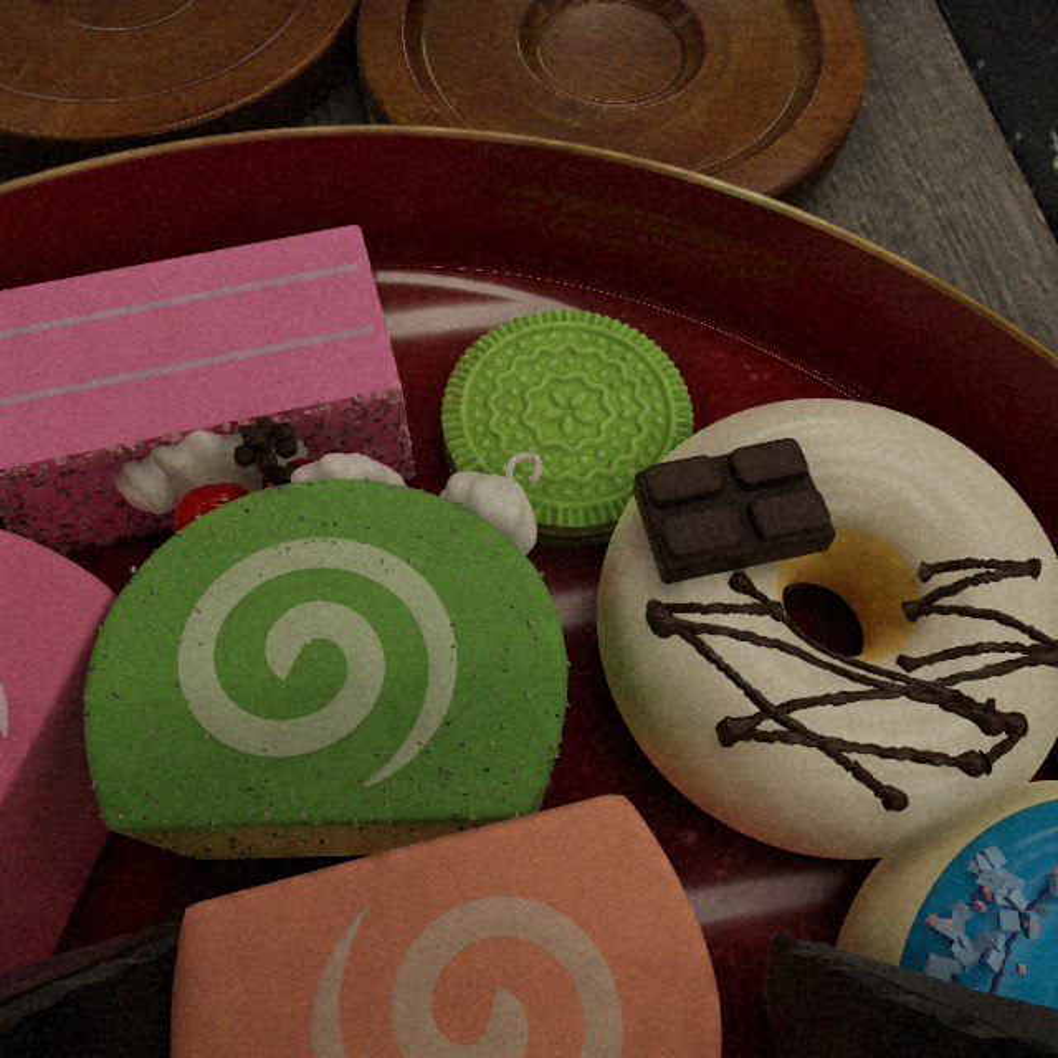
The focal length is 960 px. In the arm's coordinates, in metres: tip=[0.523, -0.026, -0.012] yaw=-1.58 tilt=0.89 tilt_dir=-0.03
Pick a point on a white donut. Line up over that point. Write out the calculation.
White donut: pixel (782, 729)
Going straight down, the gripper lands at: (498, 917)
Error right in the picture ≈ 0.036 m
Error up in the picture ≈ 0.021 m
Picture right, in the arm's axes = (cos(yaw), sin(yaw)) = (cos(-1.58), sin(-1.58)) = (-0.009, -1.000)
Picture up, in the arm's axes = (-sin(yaw), cos(yaw)) = (1.000, -0.009)
Move = error right × picture right + error up × picture up = 0.036 × (-0.009, -1.000) + 0.021 × (1.000, -0.009) = (0.021, -0.036) m
New position = tip + move = (0.523, -0.026) + (0.021, -0.036) = (0.544, -0.062) m
Length of the move = √(0.021² + (-0.036)²) = 0.042 m
Already lined up (within 0.02 m)? 0.042 ≥ 0.02, so no
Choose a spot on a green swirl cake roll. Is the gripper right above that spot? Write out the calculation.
Green swirl cake roll: pixel (328, 693)
Going straight down, the gripper lands at: (498, 917)
Error right in the picture ≈ -0.021 m
Error up in the picture ≈ 0.024 m
Picture right, in the arm's axes = (cos(yaw), sin(yaw)) = (cos(-1.58), sin(-1.58)) = (-0.009, -1.000)
Picture up, in the arm's axes = (-sin(yaw), cos(yaw)) = (1.000, -0.009)
Move = error right × picture right + error up × picture up = -0.021 × (-0.009, -1.000) + 0.024 × (1.000, -0.009) = (0.024, 0.021) m
New position = tip + move = (0.523, -0.026) + (0.024, 0.021) = (0.547, -0.005) m
Length of the move = √(0.024² + 0.021²) = 0.032 m
Lined up (within 0.02 m)? 0.032 ≥ 0.02, so no
